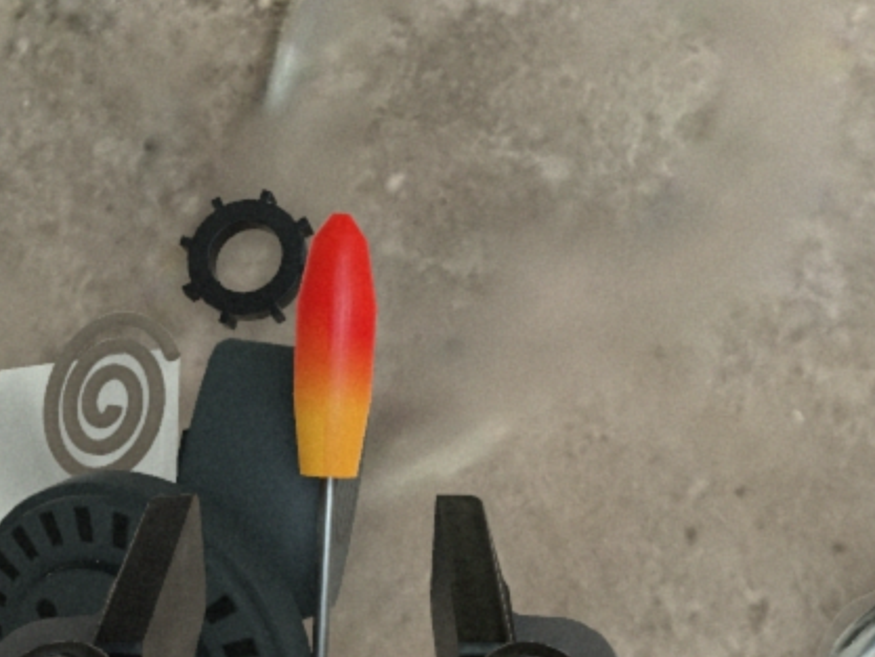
**Distance from the end of the fingers to the red yellow screwdriver handle located at 322,412, please.
[1] 10.4 cm
[2] 14.9 cm
[3] 21.4 cm**
[1]

**Robot, is the black ring nut located at 275,303 under 7 cm from your finger tips?
[1] No
[2] Yes**
[1]

**Measure how far the grey mosquito coil located at 145,322 is from the gripper's fingertips.
[1] 11.7 cm
[2] 5.8 cm
[3] 16.7 cm
[4] 8.3 cm**
[3]

